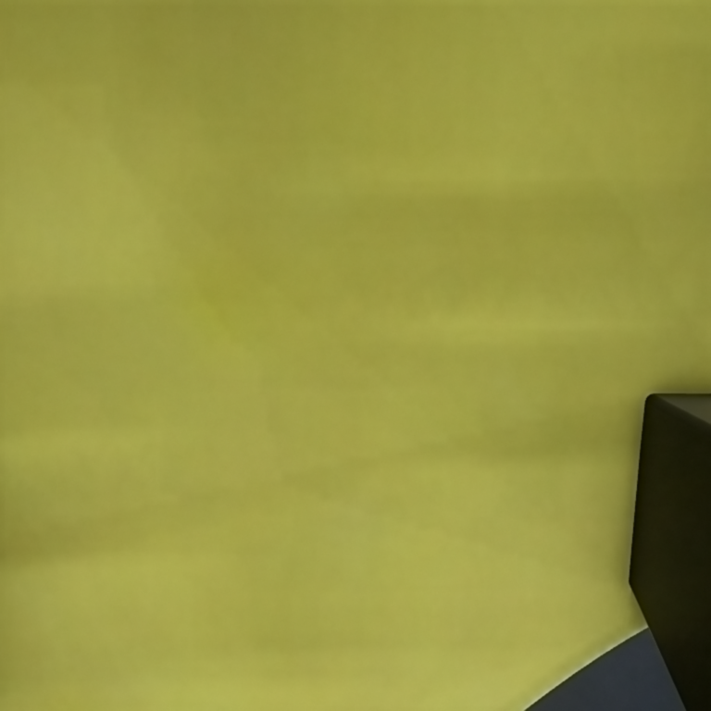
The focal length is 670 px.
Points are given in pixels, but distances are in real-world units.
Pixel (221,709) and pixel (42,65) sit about 2.4 in from each other.
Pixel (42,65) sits 2.1 in from the camera.
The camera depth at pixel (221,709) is 2.7 in.
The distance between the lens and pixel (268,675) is 2.7 in.
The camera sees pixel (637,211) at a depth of 2.2 in.
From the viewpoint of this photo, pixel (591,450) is 2.4 in away.
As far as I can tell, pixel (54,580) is 2.6 in from the camera.
